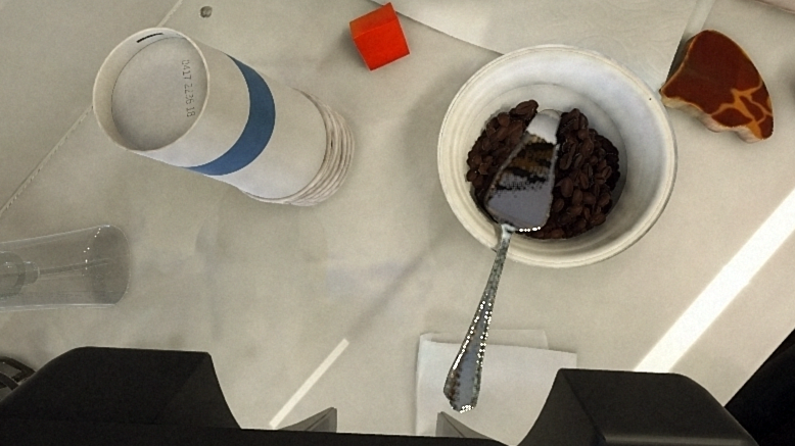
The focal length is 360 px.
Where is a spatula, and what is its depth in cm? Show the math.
Location: (533, 165)
Opposite edges: (465, 411), (540, 112)
Span in the image = √((540 − 465)² + (411 − 112)²) = 308 px
Real span ≈ 21.8 cm
Distance from the camera = focal length × real span ÷ span in the image = 360 × 21.8 ÷ 308 = 25.5 cm
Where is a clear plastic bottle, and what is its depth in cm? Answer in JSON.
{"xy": [103, 269], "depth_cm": 32.0}
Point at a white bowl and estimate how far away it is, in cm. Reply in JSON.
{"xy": [607, 96], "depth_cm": 26.0}
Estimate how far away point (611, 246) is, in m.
0.233
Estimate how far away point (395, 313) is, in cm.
30.5
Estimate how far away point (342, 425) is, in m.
0.301
